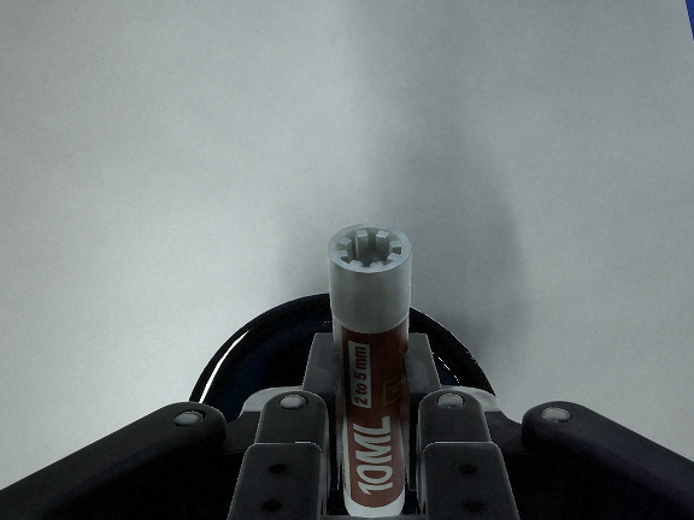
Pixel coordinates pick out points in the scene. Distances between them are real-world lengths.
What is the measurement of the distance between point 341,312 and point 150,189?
0.200m

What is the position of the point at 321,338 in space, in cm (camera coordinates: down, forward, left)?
(1.9, 17.0, 0.6)

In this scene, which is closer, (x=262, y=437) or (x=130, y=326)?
(x=262, y=437)

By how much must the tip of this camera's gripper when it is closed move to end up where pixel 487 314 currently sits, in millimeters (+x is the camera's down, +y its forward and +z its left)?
(-4, 133, -57)

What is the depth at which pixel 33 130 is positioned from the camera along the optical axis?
327mm

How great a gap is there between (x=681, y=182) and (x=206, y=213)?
21.5cm

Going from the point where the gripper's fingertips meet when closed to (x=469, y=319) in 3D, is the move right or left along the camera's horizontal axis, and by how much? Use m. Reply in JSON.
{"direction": "right", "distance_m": 0.049}

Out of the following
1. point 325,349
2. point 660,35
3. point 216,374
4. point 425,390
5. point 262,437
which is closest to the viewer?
point 262,437

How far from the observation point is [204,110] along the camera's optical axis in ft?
1.061

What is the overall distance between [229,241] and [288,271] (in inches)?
1.19

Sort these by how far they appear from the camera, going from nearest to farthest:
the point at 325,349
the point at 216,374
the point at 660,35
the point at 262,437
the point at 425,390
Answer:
the point at 262,437 → the point at 425,390 → the point at 325,349 → the point at 216,374 → the point at 660,35

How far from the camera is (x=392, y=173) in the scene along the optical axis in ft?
1.040

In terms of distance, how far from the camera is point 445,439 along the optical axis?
11.6cm

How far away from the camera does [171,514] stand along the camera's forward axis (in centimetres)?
12.7

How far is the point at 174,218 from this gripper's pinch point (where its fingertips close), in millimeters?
174

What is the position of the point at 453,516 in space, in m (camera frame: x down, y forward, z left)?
(0.033, 0.090, -0.014)

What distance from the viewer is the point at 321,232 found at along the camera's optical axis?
0.317m

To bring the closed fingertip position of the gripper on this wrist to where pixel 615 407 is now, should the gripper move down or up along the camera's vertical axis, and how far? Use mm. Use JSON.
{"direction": "down", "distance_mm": 37}

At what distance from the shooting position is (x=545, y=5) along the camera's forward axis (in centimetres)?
31.8

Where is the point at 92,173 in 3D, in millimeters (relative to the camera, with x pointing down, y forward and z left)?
(-40, 324, 117)

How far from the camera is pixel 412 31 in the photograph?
32.1 cm

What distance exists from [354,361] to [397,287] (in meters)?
0.023

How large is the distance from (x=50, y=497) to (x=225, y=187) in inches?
8.99

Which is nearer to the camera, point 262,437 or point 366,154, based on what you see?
point 262,437

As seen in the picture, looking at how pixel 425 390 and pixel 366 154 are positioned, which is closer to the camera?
pixel 425 390

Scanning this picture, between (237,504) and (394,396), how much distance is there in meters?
0.075

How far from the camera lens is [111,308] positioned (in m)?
0.320
